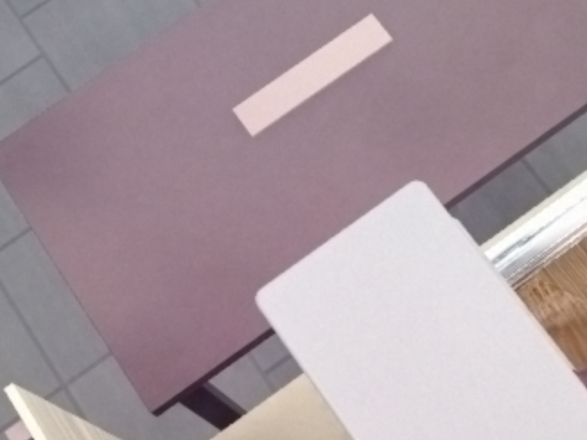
### Estimate the camera's range to the spot at x=551, y=189. Report lengths in feet. Tell me briefly.
It's about 7.5 feet away.

### Estimate the camera's range to the spot at x=374, y=110. Report lengths in feet. Tell me briefly.
It's about 5.2 feet away.

### Estimate the camera's range to the spot at x=252, y=78. Report lengths in feet. Tell me briefly.
It's about 5.4 feet away.

### Estimate the camera's range to the spot at x=302, y=273. Report lengths in feet. Tell me briefly.
It's about 2.9 feet away.

### Estimate the camera's range to the spot at x=304, y=194. Report lengths in feet. Tell me briefly.
It's about 5.2 feet away.

### Estimate the camera's range to the spot at x=440, y=27. Report lengths in feet. Tell me briefly.
It's about 5.3 feet away.

### What distance is the spot at x=105, y=35 from the camera at? Report lengths in feet. Tell me briefly.
Around 8.6 feet.

